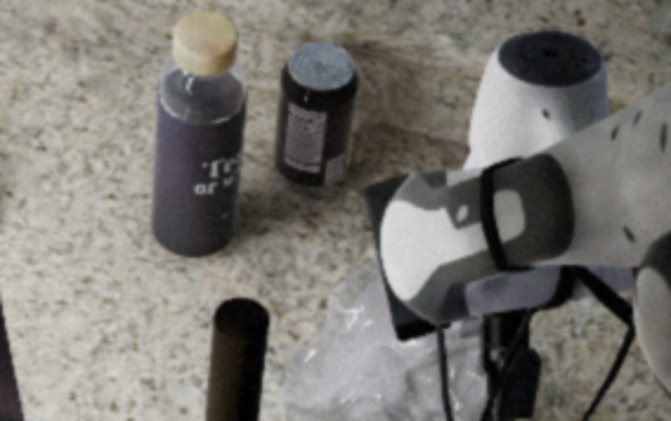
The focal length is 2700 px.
The point at (662, 287) and the black can at pixel (308, 93): distance? I need it in metres. No need to be exact.
They're about 0.9 m apart.

quick check: the point at (662, 287) or the point at (55, 372) closer to cam?
The point at (662, 287), I think.

Quick sanity check: the point at (147, 315) more than 0.99 m out from the camera? Write 1 for yes and 0 for no.
1

Along the viewing direction, how far away is the black can at pixel (308, 93)? I need it in metres. No need to be exact.
Roughly 2.2 m from the viewpoint.

Length of the straight line joining the point at (114, 379) and the point at (204, 332)? I need it in metres. No need to be exact.
It comes to 0.1 m.

What is the distance between the camera and the point at (67, 69)? I need it in metres. No need to be exact.
About 2.4 m from the camera.

Compute the depth of the point at (22, 152) in camera coordinates. I need it in metres. No need to be exact.
The depth is 2.3 m.

What is the depth value of the point at (204, 332)? I need it in metres. No need to be exact.
I'd estimate 2.2 m.

